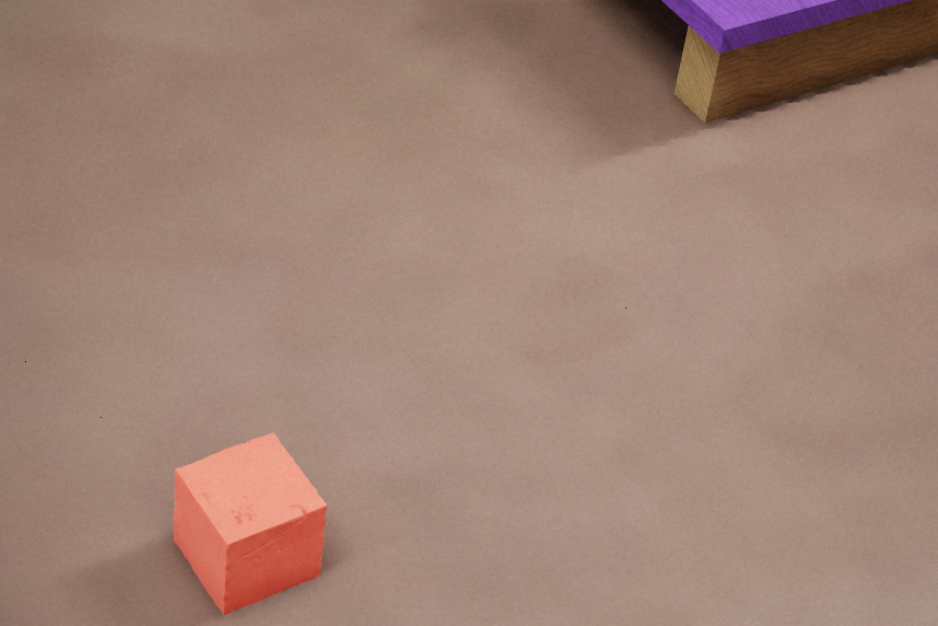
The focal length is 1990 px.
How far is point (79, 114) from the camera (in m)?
1.38
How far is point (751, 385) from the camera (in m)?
1.27
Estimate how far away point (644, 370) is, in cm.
126.6
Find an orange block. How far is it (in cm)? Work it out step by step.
Pixel: (244, 548)
Edges: (221, 451), (278, 593)
Span in pixels = √((278 − 221)² + (593 − 451)²) = 153 px
Actual span ≈ 8.4 cm
Distance from the camera = focal length × actual span ÷ span in pixels = 1990 × 8.4 ÷ 153 = 109.3 cm
